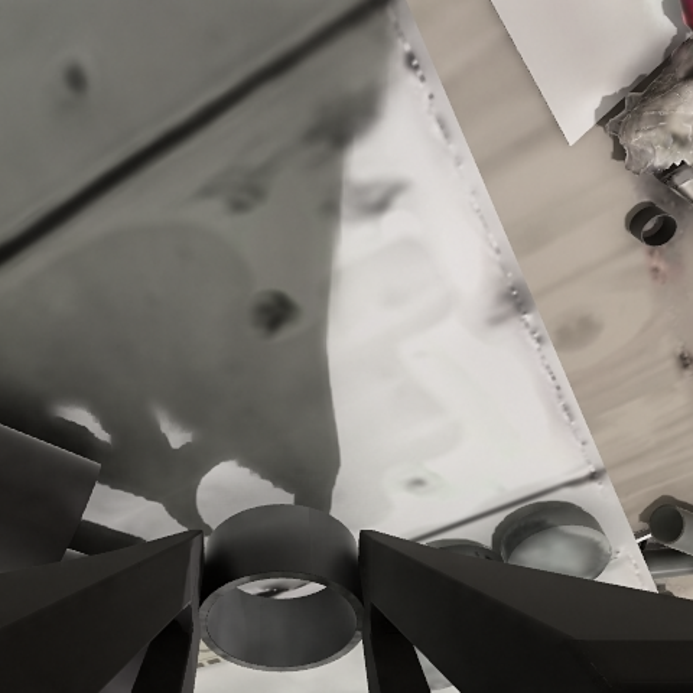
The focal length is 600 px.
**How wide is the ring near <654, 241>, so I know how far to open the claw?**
approx. 2.6 cm

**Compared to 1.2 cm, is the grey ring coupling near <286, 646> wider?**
yes

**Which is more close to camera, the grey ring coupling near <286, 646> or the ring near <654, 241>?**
the grey ring coupling

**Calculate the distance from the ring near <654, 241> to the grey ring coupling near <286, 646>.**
approx. 38.4 cm

